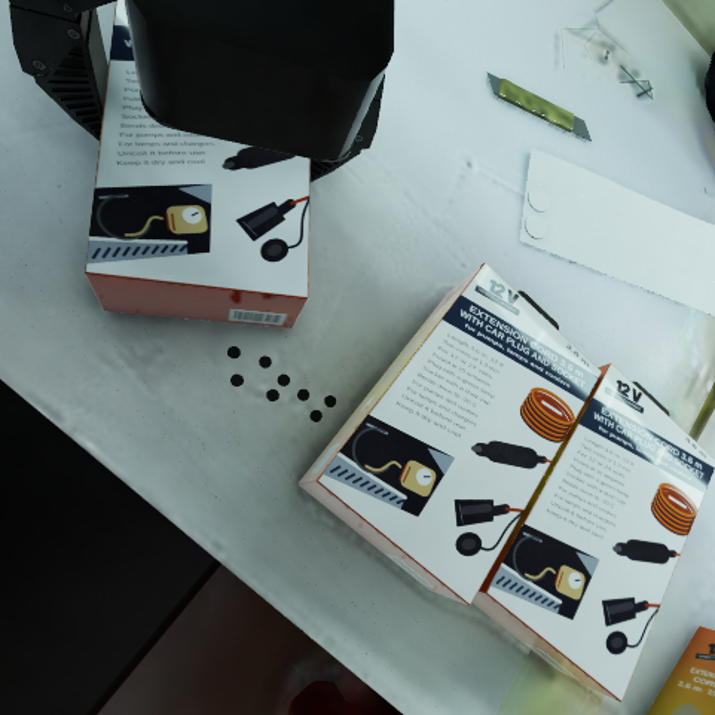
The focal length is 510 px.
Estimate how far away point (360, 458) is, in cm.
24.9
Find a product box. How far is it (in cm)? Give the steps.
Pixel: (596, 537)
Endpoints: (542, 659), (671, 419)
Size in the image = sqrt((671 - 542)**2 + (659 - 419)**2) = 272 px
Actual size ~ 16.7 cm
Depth = focal length * actual size / size in the image = 510 * 16.7 / 272 = 31.3 cm
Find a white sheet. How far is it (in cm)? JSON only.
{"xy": [626, 251], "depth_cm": 41.2}
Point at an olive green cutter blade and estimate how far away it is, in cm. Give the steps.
Pixel: (525, 100)
Endpoints: (490, 82), (588, 131)
Size in the image = sqrt((588 - 490)**2 + (131 - 82)**2) = 110 px
Actual size ~ 9.4 cm
Depth = focal length * actual size / size in the image = 510 * 9.4 / 110 = 43.6 cm
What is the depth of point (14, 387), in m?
0.249
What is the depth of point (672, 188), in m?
0.451
